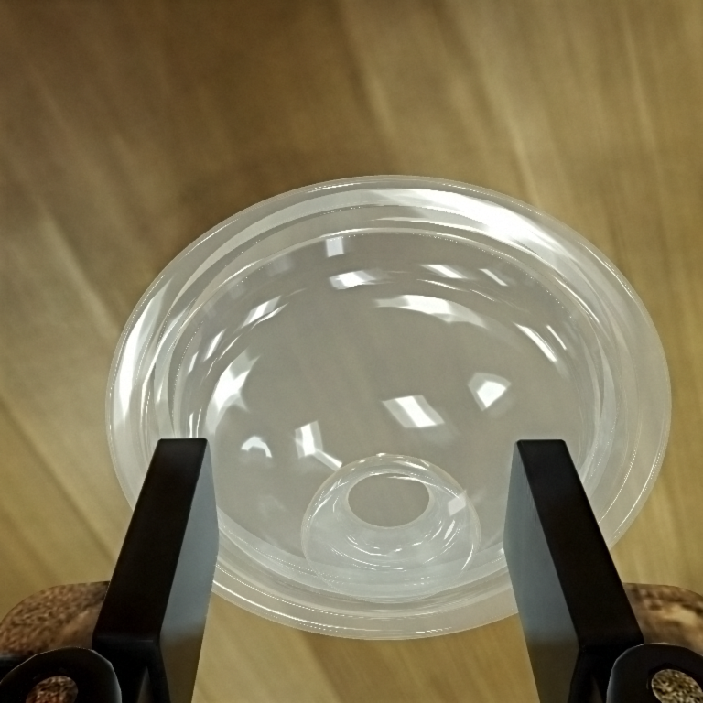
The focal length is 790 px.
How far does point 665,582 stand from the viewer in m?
0.164

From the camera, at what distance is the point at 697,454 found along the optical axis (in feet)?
0.484

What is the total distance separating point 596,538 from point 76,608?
2.44 inches

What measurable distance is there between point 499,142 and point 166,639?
82mm

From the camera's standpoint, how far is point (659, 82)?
0.375 ft

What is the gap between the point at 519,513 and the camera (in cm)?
11.3

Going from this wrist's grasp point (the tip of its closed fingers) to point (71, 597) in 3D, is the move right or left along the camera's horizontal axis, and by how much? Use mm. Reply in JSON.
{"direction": "left", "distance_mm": 34}

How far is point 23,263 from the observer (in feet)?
0.425

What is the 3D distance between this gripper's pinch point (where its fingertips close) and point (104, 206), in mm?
59

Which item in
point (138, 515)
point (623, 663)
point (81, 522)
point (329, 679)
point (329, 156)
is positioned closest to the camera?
point (623, 663)

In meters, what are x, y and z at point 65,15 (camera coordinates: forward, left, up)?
(0.111, 0.040, 0.047)

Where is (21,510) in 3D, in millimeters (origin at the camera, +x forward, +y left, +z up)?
(156, 65, -31)

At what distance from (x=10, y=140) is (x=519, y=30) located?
7.6 centimetres

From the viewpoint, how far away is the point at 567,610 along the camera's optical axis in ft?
0.291

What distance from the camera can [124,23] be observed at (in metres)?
0.111

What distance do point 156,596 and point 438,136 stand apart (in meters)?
0.075

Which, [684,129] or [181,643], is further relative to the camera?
[684,129]

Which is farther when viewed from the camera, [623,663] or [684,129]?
[684,129]

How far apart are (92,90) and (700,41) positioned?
0.285 ft

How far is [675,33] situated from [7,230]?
0.104 metres

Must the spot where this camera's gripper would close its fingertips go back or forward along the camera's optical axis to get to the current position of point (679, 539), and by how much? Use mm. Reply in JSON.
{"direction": "forward", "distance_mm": 37}

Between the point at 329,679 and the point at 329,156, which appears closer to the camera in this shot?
the point at 329,156

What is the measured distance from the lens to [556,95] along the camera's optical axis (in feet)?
0.379

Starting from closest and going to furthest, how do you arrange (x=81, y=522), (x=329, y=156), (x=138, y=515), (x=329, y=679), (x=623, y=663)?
(x=623, y=663), (x=138, y=515), (x=329, y=156), (x=81, y=522), (x=329, y=679)

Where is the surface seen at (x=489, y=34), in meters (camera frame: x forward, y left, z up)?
(0.111, -0.019, 0.044)

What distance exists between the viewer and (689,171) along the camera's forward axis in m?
0.121

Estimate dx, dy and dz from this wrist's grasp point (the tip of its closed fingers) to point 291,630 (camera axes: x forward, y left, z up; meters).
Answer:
(0.051, 0.015, -0.040)
